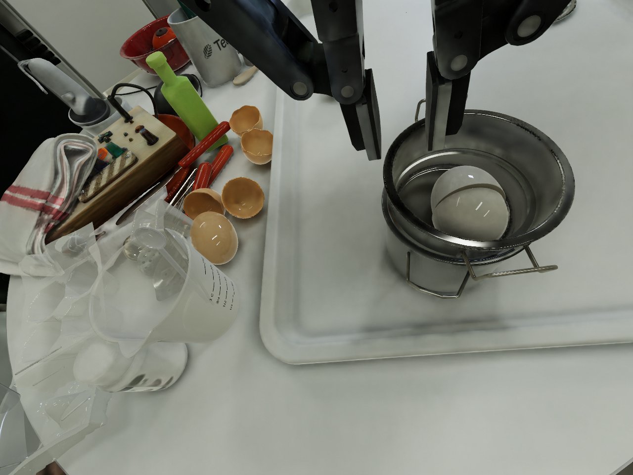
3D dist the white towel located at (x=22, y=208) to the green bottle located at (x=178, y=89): 229 mm
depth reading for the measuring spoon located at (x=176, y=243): 203 mm
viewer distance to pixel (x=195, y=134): 356 mm
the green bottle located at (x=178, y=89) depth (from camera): 309 mm
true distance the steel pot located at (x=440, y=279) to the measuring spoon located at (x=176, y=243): 202 mm
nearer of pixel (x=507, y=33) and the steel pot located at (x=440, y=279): pixel (x=507, y=33)
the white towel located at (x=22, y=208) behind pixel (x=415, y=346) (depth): 129 mm
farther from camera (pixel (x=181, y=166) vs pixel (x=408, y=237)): pixel (x=181, y=166)
